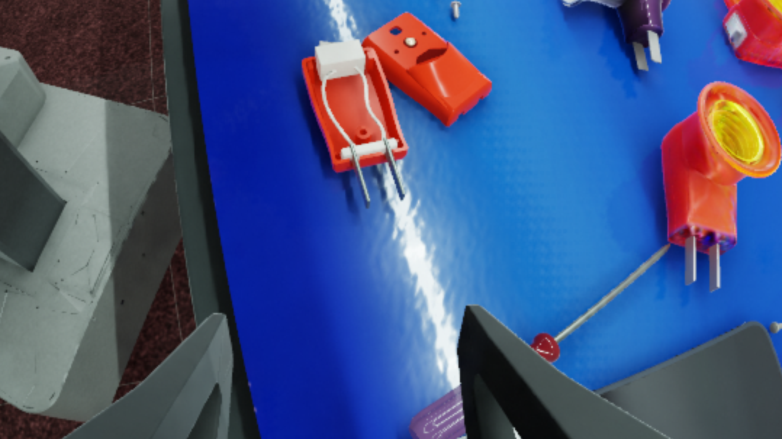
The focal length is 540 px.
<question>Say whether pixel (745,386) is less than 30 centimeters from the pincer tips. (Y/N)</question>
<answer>Y</answer>
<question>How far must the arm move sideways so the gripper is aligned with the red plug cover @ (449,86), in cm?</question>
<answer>Right 4.4 centimeters</answer>
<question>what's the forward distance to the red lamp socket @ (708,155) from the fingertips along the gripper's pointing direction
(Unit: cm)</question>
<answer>7.4 centimeters</answer>
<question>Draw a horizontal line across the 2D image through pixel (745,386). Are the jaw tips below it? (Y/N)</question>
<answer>N</answer>
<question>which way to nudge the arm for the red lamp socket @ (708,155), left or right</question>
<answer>Right</answer>
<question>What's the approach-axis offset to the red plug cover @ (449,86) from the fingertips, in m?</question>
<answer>0.122 meters</answer>
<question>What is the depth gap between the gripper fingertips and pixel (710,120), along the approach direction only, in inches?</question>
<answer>3.3 inches</answer>
